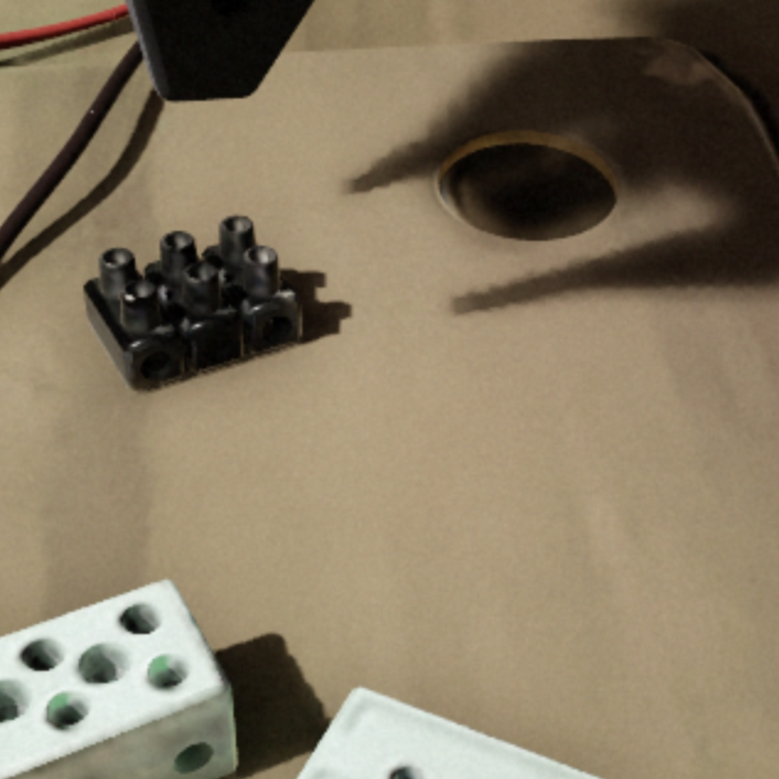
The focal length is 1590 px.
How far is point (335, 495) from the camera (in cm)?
24.5
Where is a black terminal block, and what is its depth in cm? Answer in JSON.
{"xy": [124, 303], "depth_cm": 25.4}
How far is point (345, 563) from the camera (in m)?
0.23
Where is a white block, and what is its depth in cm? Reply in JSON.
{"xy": [11, 721], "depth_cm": 18.8}
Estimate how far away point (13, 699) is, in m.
0.20
